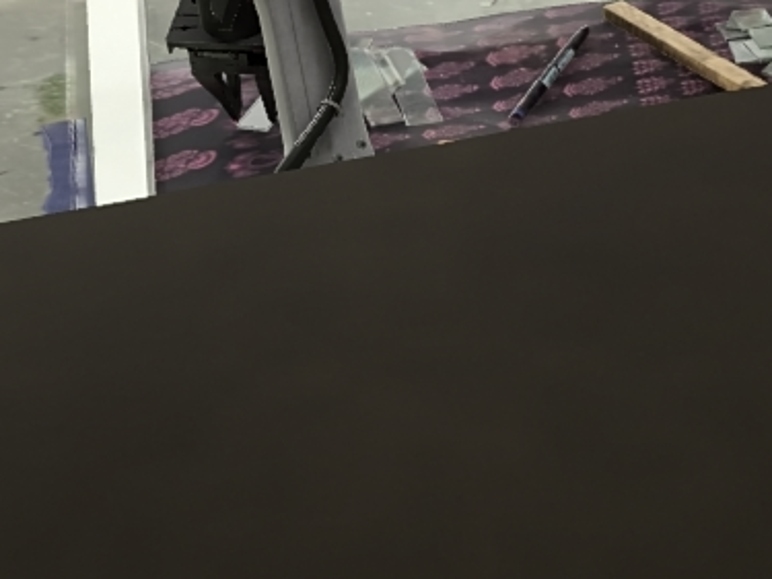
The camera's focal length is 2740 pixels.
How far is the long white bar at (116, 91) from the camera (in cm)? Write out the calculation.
Physical span: about 4.8 cm
Endpoints: (90, 92), (149, 90)
Apparent span = sqrt((149 - 90)^2 + (92 - 90)^2) = 59 px
Depth = focal length * physical span / apparent span = 2740 * 4.8 / 59 = 222.9 cm
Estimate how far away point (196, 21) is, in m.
2.06
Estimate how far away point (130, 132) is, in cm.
209.5
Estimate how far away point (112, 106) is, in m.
2.14
